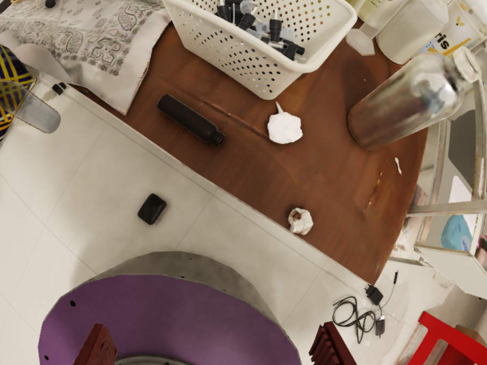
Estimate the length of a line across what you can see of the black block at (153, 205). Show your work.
Physical size ≈ 8.0 cm
Edge pixels: (143, 221), (160, 197)
Apparent size = √((160 - 143)² + (221 - 197)²) = 29 px
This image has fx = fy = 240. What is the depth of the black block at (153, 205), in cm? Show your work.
Depth = focal length × physical size / apparent size = 240 × 8.0 / 29 = 66.2 cm
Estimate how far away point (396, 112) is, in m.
0.19
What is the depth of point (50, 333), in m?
0.34
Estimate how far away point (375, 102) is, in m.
0.21
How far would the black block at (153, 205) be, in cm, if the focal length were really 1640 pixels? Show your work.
Depth = focal length × physical size / apparent size = 1640 × 8.0 / 29 = 452.4 cm
